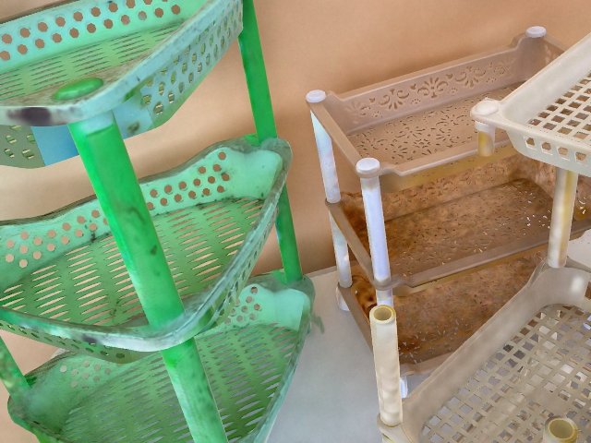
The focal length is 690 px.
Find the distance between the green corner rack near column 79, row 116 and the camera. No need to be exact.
I'd say 44 centimetres.
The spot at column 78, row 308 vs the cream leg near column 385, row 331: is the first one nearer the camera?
No
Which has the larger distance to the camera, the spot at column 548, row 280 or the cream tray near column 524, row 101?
It would be the spot at column 548, row 280.
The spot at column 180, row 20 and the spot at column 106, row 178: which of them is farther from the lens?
The farther one is the spot at column 180, row 20.
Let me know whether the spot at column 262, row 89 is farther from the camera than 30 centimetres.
Yes
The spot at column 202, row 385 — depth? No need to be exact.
It's about 62 centimetres away.
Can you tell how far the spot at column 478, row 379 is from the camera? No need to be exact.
67 centimetres, roughly.
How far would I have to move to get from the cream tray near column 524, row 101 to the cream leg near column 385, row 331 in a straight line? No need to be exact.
About 25 centimetres apart.
